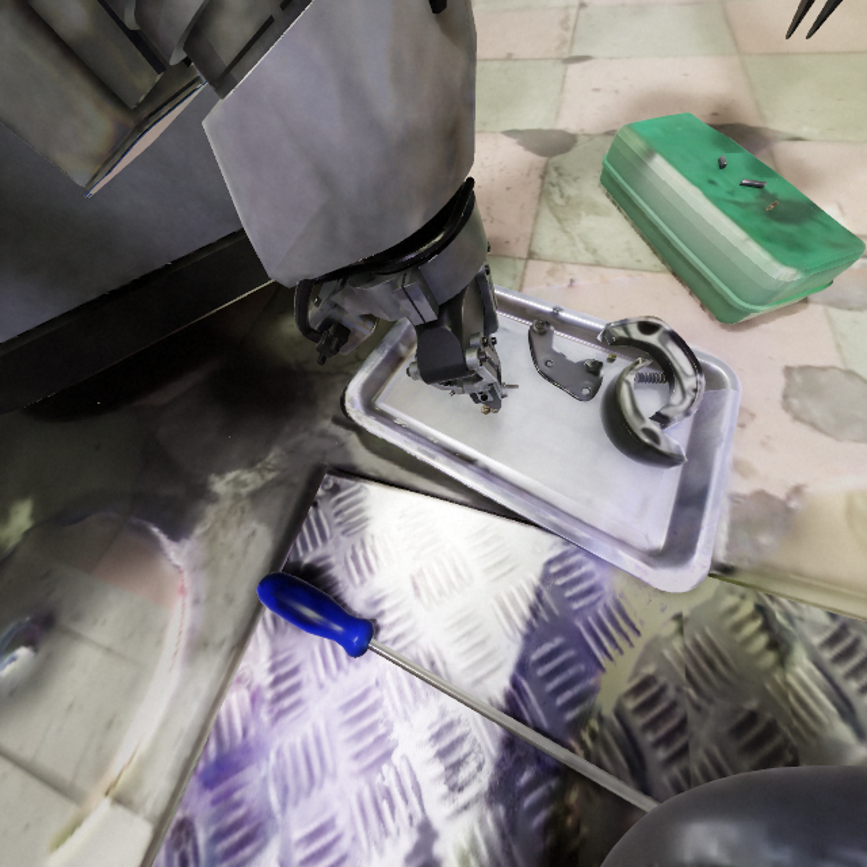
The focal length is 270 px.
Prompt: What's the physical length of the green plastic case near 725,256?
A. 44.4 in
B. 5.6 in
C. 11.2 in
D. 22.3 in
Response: C. 11.2 in

